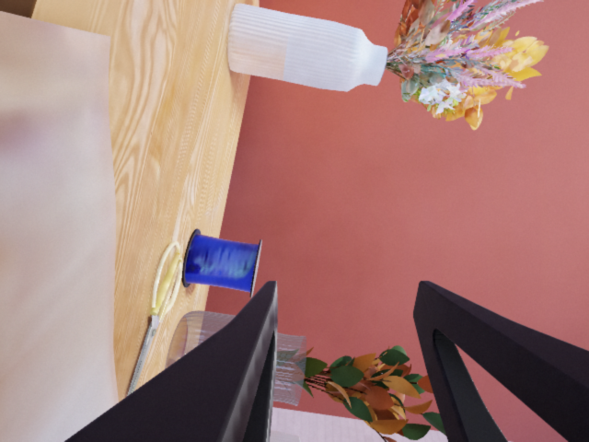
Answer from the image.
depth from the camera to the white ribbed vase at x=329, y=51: 50.3 cm
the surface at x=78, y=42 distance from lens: 16.3 cm
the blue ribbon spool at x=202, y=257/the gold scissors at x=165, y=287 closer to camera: the gold scissors
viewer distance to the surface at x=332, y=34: 50.2 cm
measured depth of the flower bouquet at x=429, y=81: 51.7 cm
